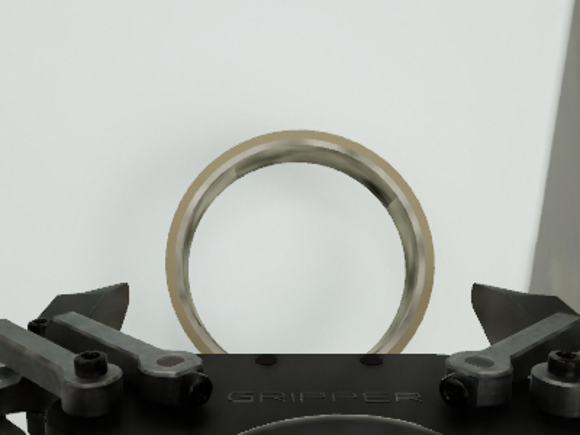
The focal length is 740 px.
* **distance camera to the point at <396, 297>:** 10.1 inches
* **distance from camera to the beige tape roll at <202, 193>:** 9.3 inches
* **real distance the point at <108, 406> to the beige tape roll at <202, 193>:** 5.0 inches
* **the point at <257, 32> depth (from camera):** 10.7 inches
